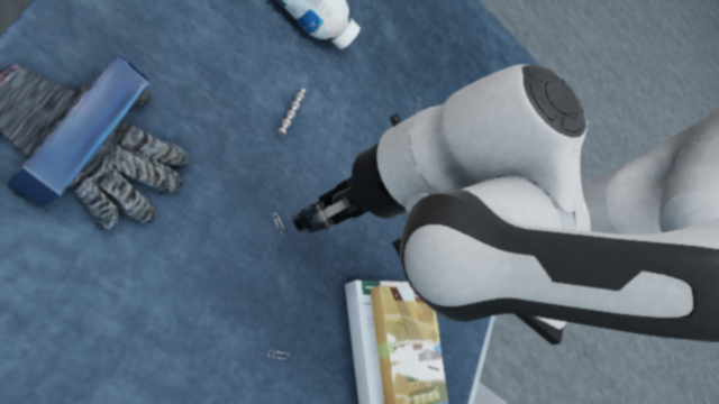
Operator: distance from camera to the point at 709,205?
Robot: 0.79 metres
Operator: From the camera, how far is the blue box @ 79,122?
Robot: 0.71 metres
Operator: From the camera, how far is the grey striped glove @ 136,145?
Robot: 0.79 metres
